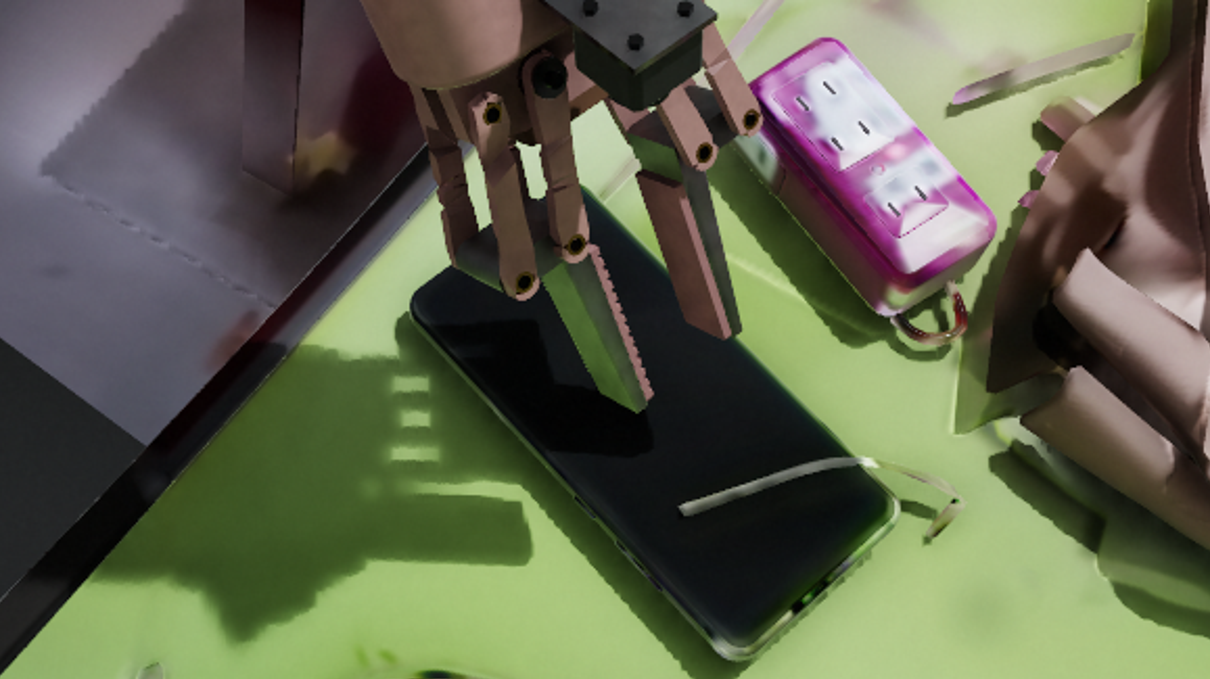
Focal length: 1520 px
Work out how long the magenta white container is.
10.7 cm
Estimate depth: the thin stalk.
49.6 cm
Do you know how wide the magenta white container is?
5.4 cm
